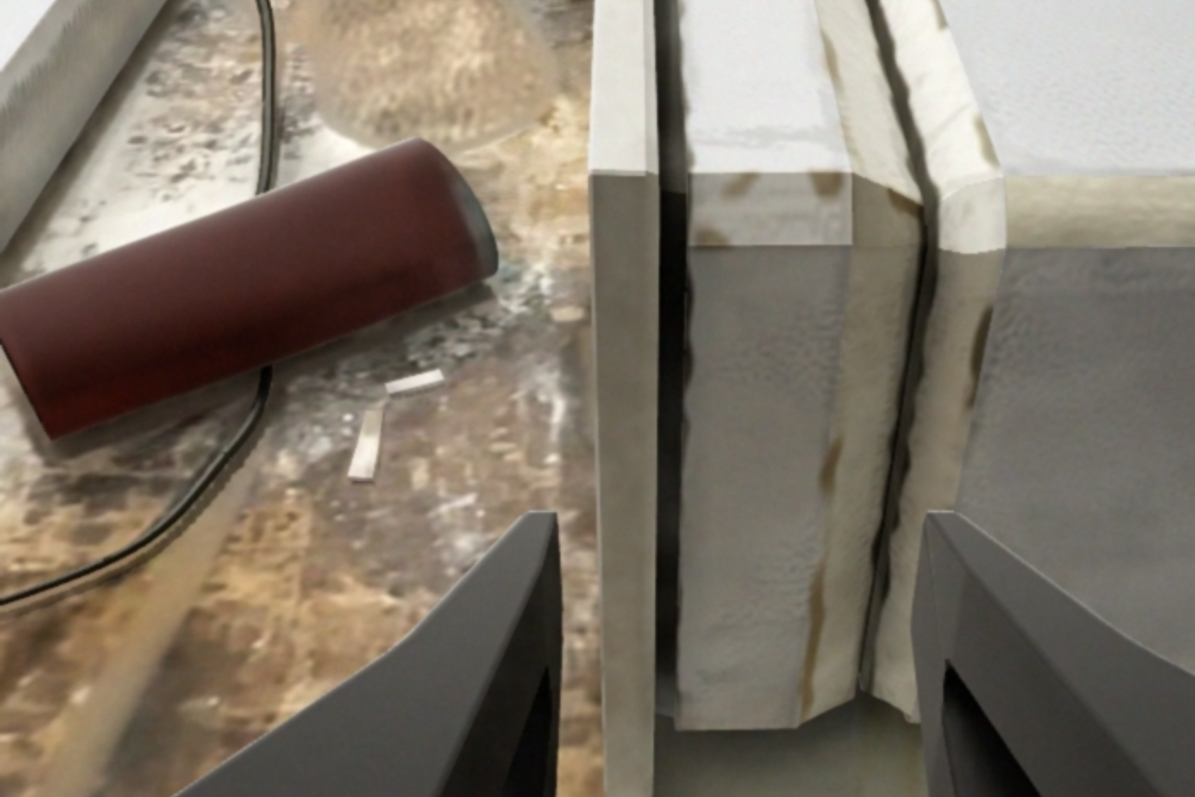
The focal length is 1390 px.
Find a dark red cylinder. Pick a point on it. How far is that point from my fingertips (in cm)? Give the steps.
Where the fingertips would meet: at (738, 566), depth ≈ 12.9 cm
Dark red cylinder: at (135, 301), depth ≈ 29.2 cm
Forward = object depth − fingertip depth = 29.2 − 12.9 = 16.3 cm
Right of the fingertips ≈ -11.8 cm
Down from the fingertips ≈ -4.3 cm
Total distance = √(forward² + right² + down²) = √(16.3² + (-11.8)² + (-4.3)²) = 20.6 cm
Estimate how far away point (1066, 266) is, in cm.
16.8
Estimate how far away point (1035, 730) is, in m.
0.092
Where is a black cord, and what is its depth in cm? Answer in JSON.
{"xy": [259, 407], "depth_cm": 30.2}
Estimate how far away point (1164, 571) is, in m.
0.203
